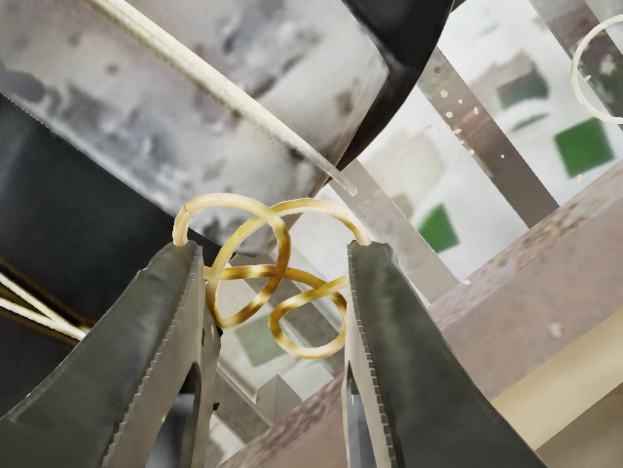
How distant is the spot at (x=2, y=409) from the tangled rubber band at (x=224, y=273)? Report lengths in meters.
0.089 m

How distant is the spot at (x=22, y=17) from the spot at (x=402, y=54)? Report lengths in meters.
0.076 m

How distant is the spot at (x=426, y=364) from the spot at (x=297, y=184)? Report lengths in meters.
0.088 m

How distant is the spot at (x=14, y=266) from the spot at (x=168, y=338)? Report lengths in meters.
0.094 m

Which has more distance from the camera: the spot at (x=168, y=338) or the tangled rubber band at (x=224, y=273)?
the tangled rubber band at (x=224, y=273)

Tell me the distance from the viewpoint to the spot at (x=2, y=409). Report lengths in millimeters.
153 mm

